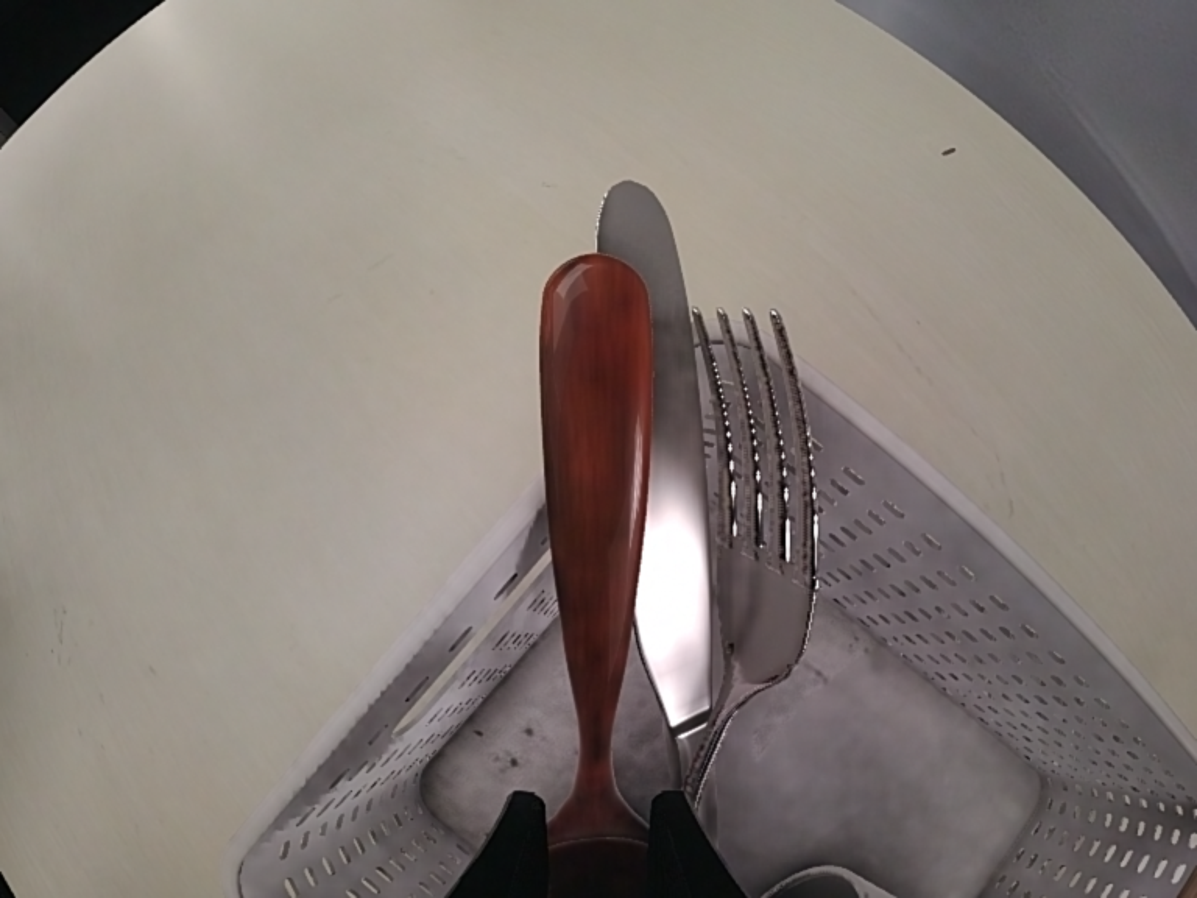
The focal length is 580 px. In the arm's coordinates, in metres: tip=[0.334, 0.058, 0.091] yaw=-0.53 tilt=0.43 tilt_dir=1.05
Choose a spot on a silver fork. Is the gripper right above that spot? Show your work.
Silver fork: pixel (753, 622)
Spot straight below the gripper: (597, 789)
Gap right in the image: about 0.029 m
Gap up in the image: about 0.038 m
Image right, in the arm's axes = (cos(yaw), sin(yaw)) = (cos(-0.53), sin(-0.53)) = (0.863, -0.506)
Image up, in the arm's axes = (-sin(yaw), cos(yaw)) = (0.506, 0.863)
Move = gap right * image right + gap up * image up = 0.029 * (0.863, -0.506) + 0.038 * (0.506, 0.863) = (0.044, 0.018) m
Goal = tip + move = (0.334, 0.058) + (0.044, 0.018) = (0.378, 0.076) m
Distance to move = sqrt(0.044^2 + 0.018^2) = 0.048 m
Lined up (within 0.02 m)? 0.048 >= 0.02, so no
